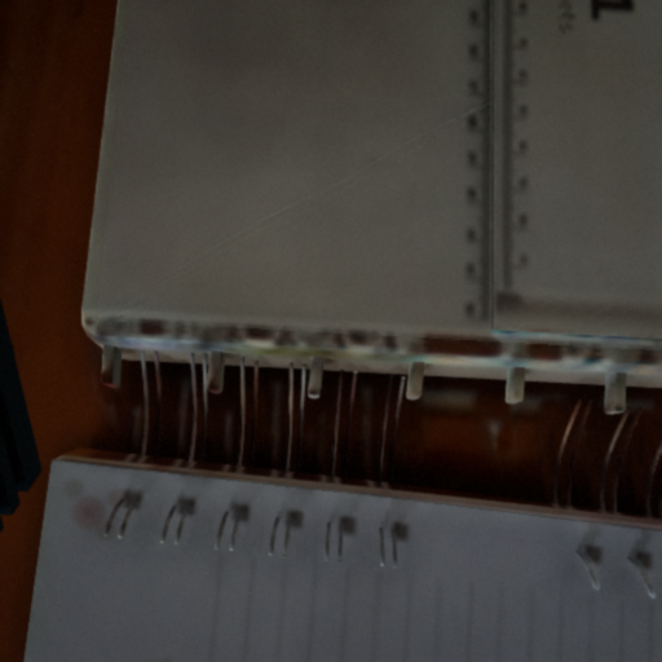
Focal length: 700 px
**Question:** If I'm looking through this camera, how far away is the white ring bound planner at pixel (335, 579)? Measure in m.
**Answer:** Approximately 0.171 m

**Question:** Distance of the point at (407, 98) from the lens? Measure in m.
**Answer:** Approximately 0.182 m

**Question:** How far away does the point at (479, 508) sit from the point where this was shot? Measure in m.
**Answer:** Approximately 0.174 m

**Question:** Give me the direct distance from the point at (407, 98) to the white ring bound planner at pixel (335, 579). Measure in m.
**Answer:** Approximately 0.123 m

